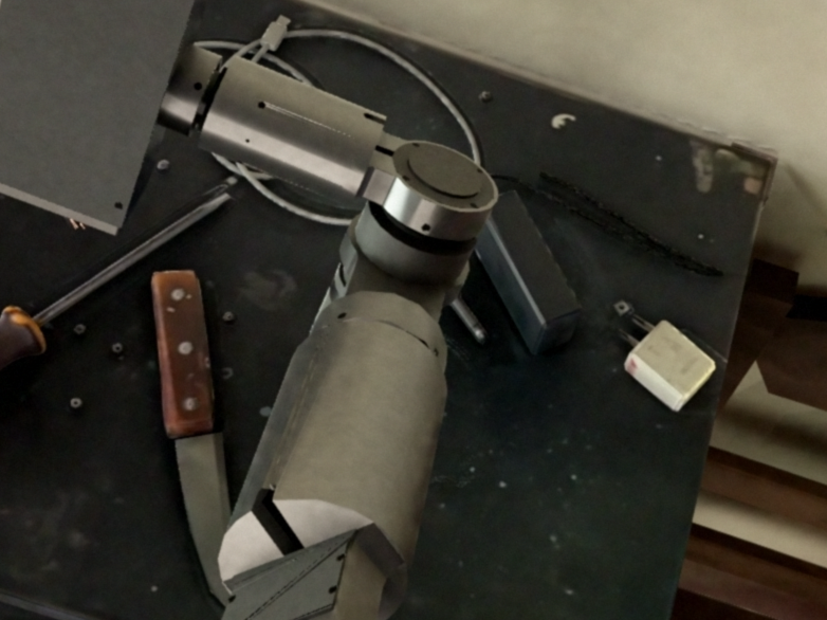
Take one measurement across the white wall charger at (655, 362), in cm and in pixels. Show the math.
True size ≈ 4.0 cm
Edges: (639, 381), (681, 333)
Size in pixels = sqrt((681 - 639)^2 + (381 - 333)^2) = 64 px
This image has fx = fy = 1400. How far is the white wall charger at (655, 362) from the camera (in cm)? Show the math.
Distance from the camera = focal length * true size / size in pixels = 1400 * 4.0 / 64 = 87.5 cm
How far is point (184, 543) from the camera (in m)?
0.748
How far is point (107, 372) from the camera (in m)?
0.790
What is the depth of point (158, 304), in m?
0.803
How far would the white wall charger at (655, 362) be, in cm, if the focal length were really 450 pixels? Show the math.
Distance from the camera = focal length * true size / size in pixels = 450 * 4.0 / 64 = 28.1 cm
